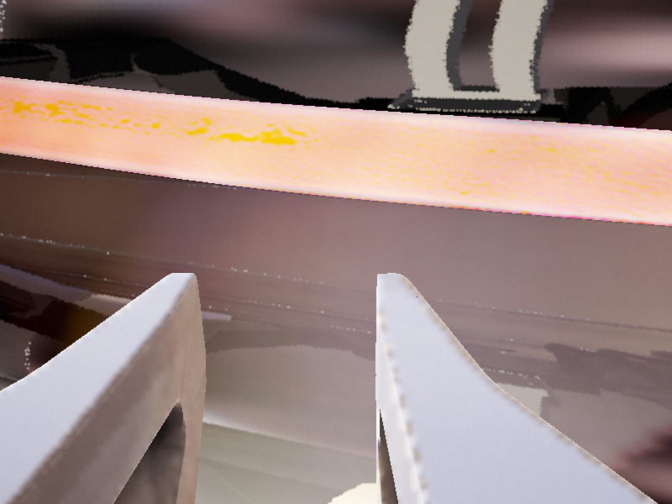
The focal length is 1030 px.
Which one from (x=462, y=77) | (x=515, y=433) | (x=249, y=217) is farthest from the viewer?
(x=249, y=217)

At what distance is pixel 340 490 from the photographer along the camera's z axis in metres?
0.285

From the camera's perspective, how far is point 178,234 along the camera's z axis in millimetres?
289

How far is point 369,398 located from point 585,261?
6.5 cm

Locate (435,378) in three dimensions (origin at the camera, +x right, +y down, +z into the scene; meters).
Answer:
(0.008, 0.010, 0.077)

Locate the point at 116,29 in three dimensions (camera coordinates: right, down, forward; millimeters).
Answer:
(-63, -63, 294)

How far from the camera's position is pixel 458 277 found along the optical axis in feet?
0.848

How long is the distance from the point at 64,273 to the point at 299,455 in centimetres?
8.7

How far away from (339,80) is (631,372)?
10.6cm

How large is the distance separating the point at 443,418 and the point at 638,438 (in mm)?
186

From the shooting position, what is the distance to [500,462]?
0.063m

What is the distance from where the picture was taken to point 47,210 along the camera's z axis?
12.12 inches

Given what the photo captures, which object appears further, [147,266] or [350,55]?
[147,266]

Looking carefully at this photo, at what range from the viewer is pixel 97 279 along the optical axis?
0.296 m

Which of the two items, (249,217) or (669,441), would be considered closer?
(669,441)

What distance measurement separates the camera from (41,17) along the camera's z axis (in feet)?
0.992

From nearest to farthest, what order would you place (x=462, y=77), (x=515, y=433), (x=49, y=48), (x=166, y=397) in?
(x=515, y=433)
(x=166, y=397)
(x=462, y=77)
(x=49, y=48)

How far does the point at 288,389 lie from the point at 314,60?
0.290 feet

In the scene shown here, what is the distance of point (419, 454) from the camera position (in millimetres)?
64

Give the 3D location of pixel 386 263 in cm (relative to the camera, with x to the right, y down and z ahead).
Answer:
(1.3, 0.3, 26.6)

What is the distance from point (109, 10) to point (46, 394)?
0.235 meters

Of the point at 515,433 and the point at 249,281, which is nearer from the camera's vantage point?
the point at 515,433

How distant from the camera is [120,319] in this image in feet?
0.304
